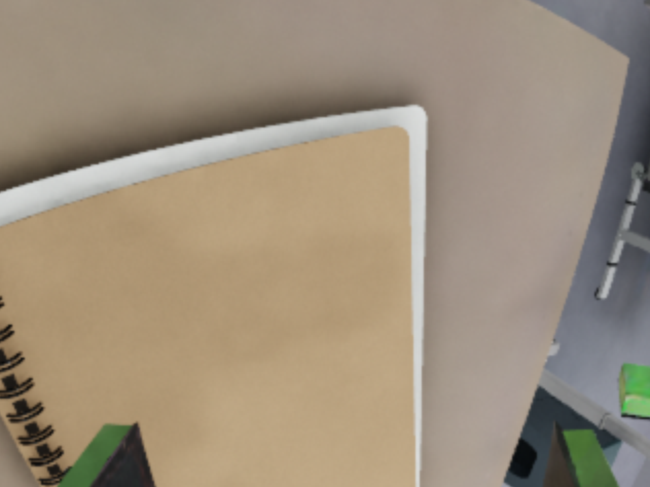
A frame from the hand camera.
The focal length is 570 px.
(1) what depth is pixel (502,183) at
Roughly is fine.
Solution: Roughly 23 centimeters.
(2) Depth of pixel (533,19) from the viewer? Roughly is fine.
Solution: Roughly 21 centimeters.
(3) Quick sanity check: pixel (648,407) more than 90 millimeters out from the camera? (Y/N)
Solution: Y.
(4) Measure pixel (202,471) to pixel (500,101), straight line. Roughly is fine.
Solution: Roughly 17 centimeters.
